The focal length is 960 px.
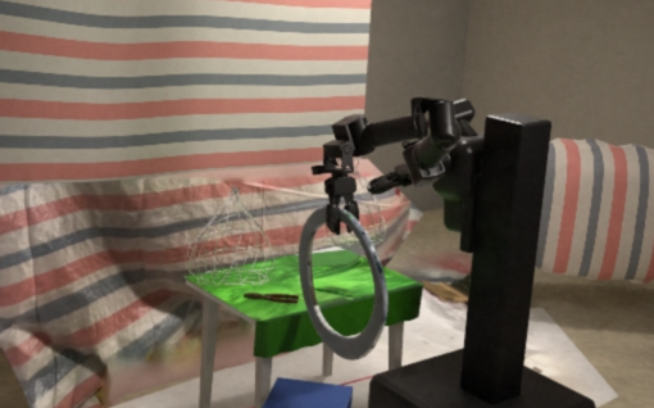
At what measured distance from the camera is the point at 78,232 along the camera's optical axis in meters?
3.479

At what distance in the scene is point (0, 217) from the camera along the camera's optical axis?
316.1cm

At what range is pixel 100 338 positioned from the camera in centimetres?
354.5

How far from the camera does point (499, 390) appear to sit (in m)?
3.248

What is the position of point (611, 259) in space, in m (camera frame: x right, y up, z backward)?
(1.309, -0.257, -4.428)

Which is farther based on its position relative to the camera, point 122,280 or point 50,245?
point 122,280

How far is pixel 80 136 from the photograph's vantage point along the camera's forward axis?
3401 mm

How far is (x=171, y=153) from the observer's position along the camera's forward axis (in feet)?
11.956

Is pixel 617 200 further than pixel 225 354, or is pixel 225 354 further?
pixel 617 200

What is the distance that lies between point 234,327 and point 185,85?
1.043 m

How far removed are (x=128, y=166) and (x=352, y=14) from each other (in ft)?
3.815

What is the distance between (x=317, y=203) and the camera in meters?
4.150

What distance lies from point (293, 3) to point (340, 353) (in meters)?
1.534

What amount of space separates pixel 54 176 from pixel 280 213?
3.348 feet

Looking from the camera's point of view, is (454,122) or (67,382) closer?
(454,122)

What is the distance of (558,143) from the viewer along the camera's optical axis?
14.531 ft

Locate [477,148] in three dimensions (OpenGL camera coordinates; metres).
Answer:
(0.495, 0.183, -3.163)

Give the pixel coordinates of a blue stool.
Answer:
(331, 399)
